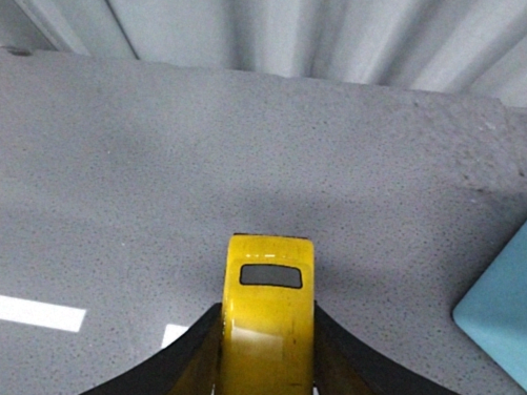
> How far ahead along the tool axis is the point at (347, 8) from the TCP in mm?
188mm.
> How far do the fingertips need to slide left or right to match up with the point at (347, 8) in mm?
Right by 104mm.
> What vertical correction in the tool frame aligns the tool tip with the point at (347, 8) in mm?
Up by 287mm.
